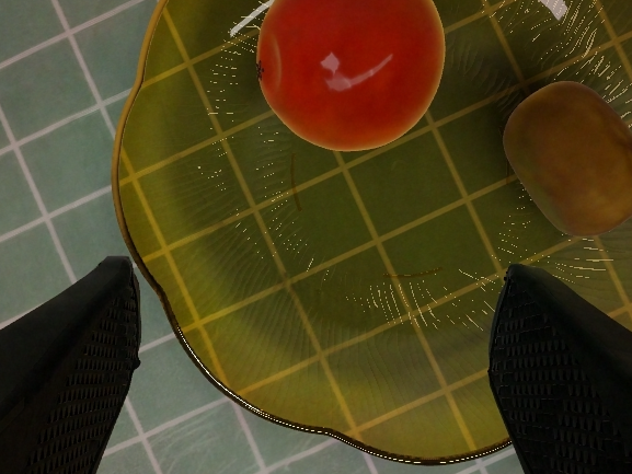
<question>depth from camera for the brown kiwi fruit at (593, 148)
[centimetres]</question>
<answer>About 23.4 cm from the camera.</answer>
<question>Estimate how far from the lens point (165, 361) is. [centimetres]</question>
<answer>It's 29.1 cm away.</answer>
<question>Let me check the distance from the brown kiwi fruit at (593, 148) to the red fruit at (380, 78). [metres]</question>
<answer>Approximately 0.088 m.</answer>
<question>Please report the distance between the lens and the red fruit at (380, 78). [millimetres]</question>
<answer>216 mm or so.</answer>
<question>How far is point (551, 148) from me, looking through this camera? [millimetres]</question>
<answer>Approximately 239 mm.</answer>
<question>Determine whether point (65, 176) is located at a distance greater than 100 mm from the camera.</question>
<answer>yes</answer>
